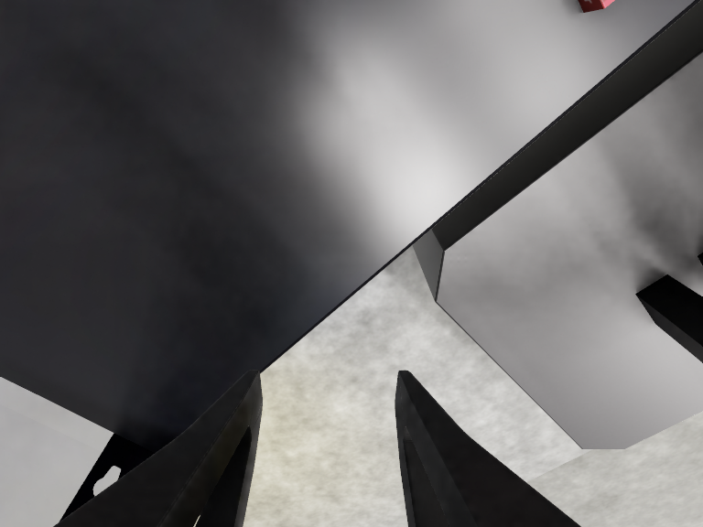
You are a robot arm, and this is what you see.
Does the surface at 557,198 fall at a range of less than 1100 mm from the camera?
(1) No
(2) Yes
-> (2) Yes
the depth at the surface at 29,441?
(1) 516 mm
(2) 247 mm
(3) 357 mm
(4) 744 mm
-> (3) 357 mm
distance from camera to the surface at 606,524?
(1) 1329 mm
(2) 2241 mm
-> (1) 1329 mm
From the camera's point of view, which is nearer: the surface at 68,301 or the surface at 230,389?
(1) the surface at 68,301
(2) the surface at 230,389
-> (2) the surface at 230,389
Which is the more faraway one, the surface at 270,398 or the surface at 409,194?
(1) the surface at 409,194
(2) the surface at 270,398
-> (2) the surface at 270,398
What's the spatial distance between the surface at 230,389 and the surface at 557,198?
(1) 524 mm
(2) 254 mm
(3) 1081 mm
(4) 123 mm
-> (1) 524 mm
